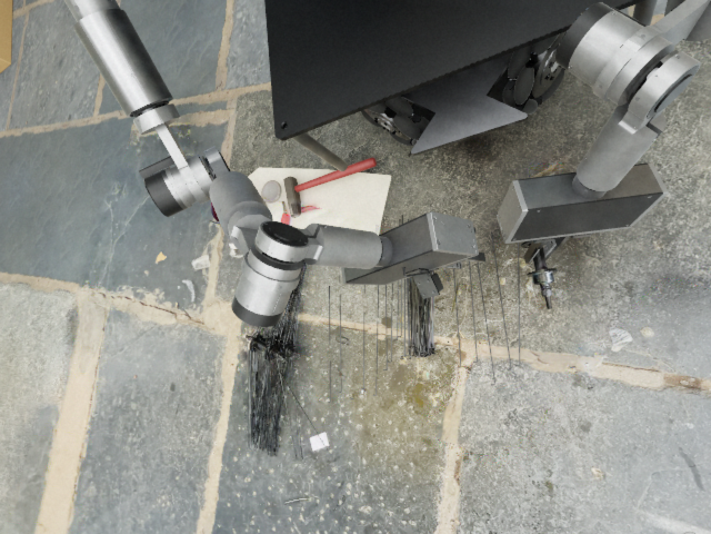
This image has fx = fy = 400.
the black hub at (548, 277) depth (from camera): 581 millimetres
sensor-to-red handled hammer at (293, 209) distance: 963 millimetres
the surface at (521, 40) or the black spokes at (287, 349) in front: the surface at (521, 40)
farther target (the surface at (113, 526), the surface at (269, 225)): the surface at (113, 526)
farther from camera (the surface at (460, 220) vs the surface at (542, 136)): the surface at (542, 136)
